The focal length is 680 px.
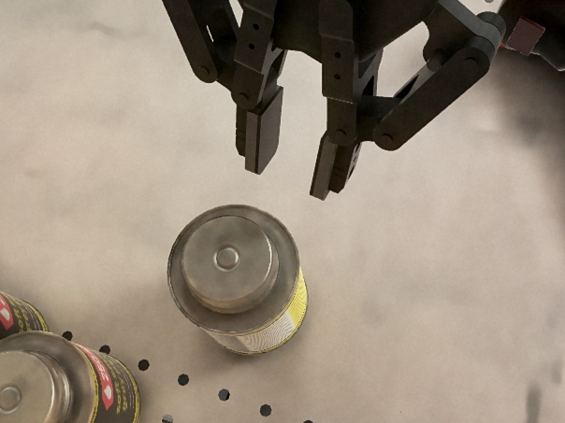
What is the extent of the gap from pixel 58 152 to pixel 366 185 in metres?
0.204

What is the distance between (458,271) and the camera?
1.321ft

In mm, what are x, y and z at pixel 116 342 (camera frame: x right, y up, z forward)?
(-99, -78, 407)

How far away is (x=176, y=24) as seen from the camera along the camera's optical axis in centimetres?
26.5

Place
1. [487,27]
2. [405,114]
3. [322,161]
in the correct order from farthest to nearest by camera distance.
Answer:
[322,161] > [405,114] > [487,27]

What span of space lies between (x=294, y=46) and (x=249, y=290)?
0.381ft

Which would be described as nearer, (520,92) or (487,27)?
(487,27)

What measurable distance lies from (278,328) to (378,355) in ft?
0.240

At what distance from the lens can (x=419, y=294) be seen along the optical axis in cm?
40.0

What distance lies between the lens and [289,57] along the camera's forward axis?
1.510ft

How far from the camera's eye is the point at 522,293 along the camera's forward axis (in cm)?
39.5

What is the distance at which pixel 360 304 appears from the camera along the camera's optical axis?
15.81 inches

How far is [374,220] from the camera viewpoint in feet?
1.370

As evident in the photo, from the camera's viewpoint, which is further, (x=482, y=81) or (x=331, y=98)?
(x=482, y=81)

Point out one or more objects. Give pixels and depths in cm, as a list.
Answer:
- shelf can (260, 279): 31.1 cm

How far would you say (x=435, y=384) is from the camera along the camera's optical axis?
1.257 ft

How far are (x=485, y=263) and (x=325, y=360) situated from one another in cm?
11.1

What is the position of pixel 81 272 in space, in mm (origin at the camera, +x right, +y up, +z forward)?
(-124, -38, 423)
